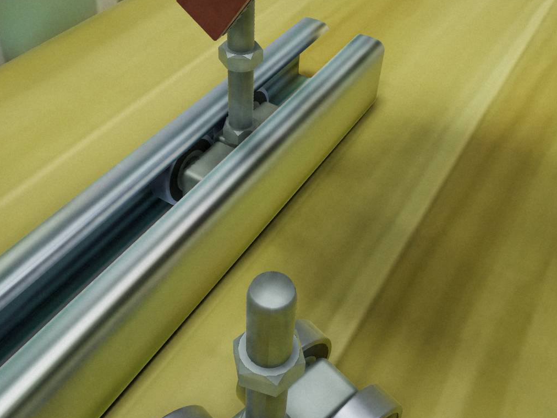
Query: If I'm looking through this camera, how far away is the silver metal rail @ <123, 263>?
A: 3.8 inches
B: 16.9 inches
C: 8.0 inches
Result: C: 8.0 inches
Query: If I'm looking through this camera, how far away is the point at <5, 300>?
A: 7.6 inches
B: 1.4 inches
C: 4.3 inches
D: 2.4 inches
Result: A: 7.6 inches
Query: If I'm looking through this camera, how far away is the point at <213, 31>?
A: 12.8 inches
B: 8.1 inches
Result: B: 8.1 inches
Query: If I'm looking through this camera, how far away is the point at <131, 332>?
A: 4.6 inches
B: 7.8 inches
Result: B: 7.8 inches
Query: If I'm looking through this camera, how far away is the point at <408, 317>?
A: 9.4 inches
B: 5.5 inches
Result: A: 9.4 inches
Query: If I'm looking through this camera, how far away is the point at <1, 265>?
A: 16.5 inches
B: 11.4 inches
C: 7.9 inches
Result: C: 7.9 inches
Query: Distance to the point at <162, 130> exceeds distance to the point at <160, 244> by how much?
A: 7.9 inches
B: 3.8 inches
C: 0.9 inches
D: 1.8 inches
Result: D: 1.8 inches
